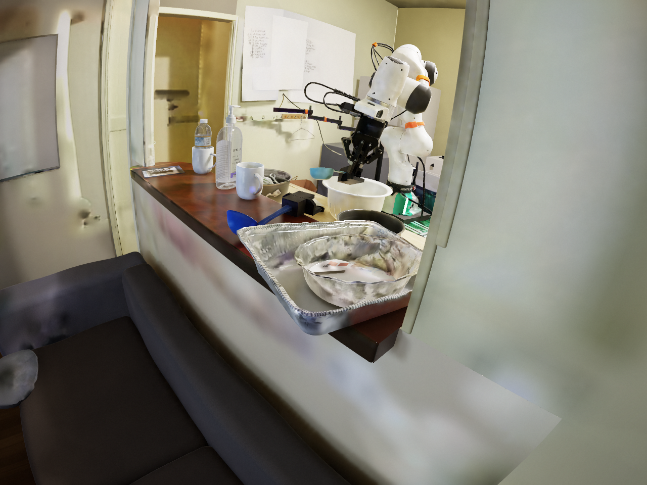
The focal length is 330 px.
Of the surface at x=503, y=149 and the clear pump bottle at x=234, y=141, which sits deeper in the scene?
the clear pump bottle at x=234, y=141
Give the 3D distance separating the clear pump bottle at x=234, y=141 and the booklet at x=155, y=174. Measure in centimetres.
about 39.6 centimeters
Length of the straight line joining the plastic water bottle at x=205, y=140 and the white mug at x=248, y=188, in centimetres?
about 36.4 centimeters
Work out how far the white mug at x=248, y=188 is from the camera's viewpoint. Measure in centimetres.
about 91.3 centimeters
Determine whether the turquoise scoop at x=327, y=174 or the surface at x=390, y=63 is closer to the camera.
the surface at x=390, y=63
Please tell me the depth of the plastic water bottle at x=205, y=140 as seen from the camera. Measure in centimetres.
about 110.8 centimeters
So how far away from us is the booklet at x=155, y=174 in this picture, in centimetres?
about 111.2 centimeters
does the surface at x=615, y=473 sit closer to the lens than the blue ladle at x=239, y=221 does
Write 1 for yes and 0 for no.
1
